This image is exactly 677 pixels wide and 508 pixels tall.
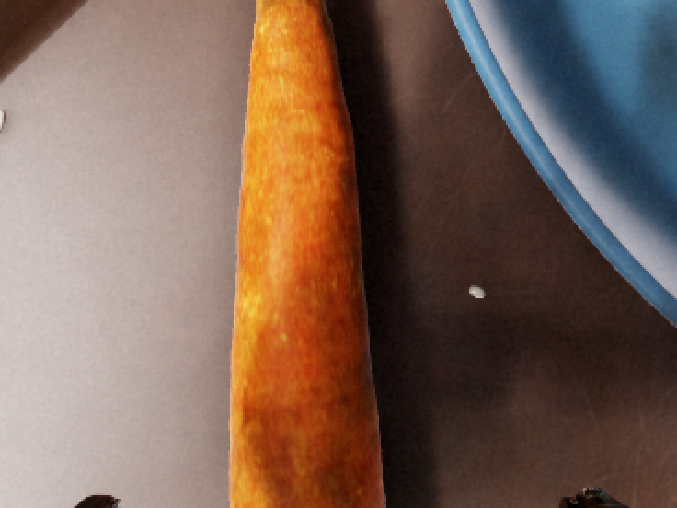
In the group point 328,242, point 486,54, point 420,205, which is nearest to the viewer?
point 486,54

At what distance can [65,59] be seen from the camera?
0.14m

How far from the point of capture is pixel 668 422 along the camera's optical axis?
0.14 meters

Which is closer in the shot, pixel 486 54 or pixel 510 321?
pixel 486 54

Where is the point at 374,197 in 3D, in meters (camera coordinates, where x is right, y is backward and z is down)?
(0.006, -0.139, -0.010)

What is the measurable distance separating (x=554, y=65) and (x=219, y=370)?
3.10 inches

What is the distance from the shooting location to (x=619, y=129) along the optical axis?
0.13 meters

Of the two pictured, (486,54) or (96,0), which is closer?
(486,54)

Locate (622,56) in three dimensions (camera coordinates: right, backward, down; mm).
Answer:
(49, -134, -34)

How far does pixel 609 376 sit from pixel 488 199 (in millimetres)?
39

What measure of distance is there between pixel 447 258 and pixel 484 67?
0.06 metres

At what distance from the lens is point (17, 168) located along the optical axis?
0.14m

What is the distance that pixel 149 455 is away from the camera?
0.14 meters

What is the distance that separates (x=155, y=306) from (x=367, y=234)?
0.04 metres

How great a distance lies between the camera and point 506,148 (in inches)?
5.44

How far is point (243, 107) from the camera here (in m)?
0.14

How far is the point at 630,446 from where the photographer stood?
0.14 metres
